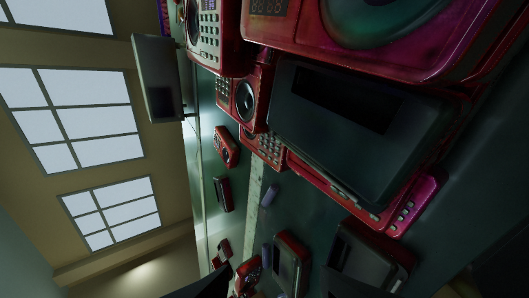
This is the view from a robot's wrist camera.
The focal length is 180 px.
Tool tip moves 0.4 m along its heading. Still short of the radio at x=252, y=267 afterwards? Answer: nope
Tool tip moves 0.2 m along its heading. Still short of the spot at pixel x=253, y=159 afterwards? Answer: yep
Tool tip moves 0.09 m along its heading. Still short of the spot at pixel x=300, y=218 afterwards? Answer: yep
The distance from the gripper fingertips to the spot at pixel x=337, y=96 is what? Answer: around 0.124 m
